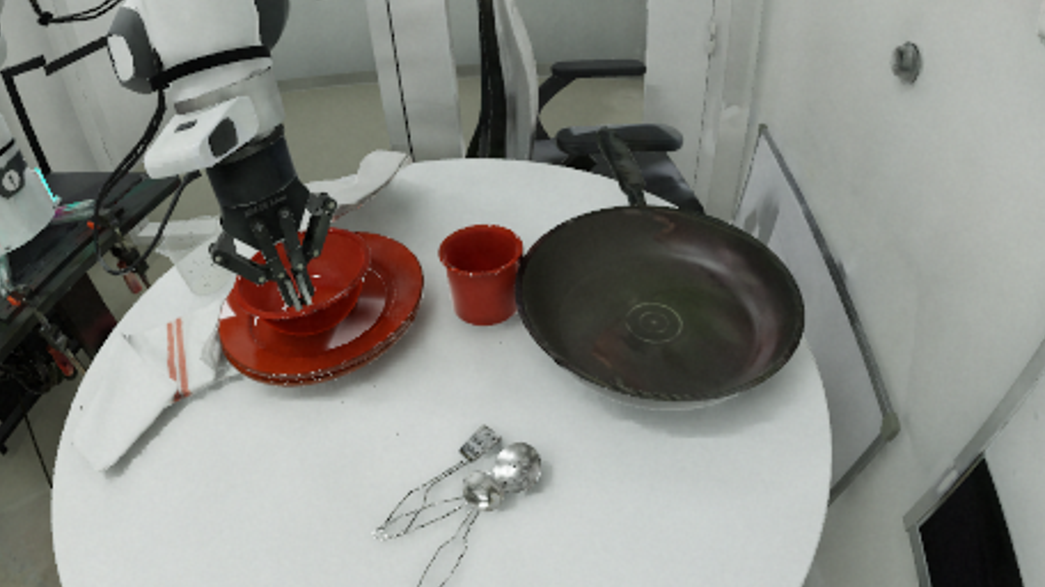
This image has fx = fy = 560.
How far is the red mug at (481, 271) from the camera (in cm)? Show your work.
Real size ≈ 11.5 cm
Endpoints: (481, 224), (481, 325)
Size in pixels = 325 - 224 = 101 px
Depth = focal length × real size / size in pixels = 560 × 11.5 / 101 = 63.8 cm
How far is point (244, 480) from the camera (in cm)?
49.9
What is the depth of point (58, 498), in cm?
47.6
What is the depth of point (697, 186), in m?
1.702
